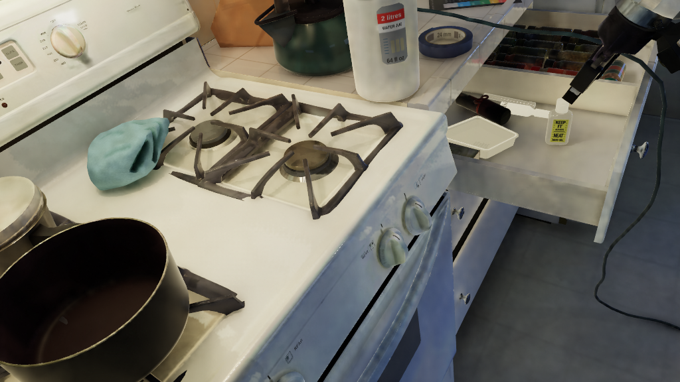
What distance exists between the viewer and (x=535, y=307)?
1579 millimetres

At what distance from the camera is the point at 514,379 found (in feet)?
4.613

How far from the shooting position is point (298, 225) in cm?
66.4

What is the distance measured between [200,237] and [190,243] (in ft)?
0.050

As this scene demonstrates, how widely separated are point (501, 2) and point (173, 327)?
102.4 cm

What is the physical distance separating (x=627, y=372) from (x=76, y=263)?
142.8 centimetres

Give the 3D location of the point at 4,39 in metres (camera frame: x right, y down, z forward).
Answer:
(-0.501, -0.227, 0.742)

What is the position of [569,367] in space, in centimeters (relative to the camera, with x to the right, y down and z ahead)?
(65.3, 50.2, 141.3)

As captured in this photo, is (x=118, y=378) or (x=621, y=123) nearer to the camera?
(x=118, y=378)

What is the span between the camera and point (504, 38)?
1.313 meters

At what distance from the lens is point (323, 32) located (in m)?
0.944

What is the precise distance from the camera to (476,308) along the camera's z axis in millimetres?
1605

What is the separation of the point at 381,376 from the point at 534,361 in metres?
0.828

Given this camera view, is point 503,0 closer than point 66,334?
No

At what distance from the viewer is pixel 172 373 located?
0.521m

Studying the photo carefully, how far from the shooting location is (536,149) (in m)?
1.005

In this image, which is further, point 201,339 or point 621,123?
point 621,123
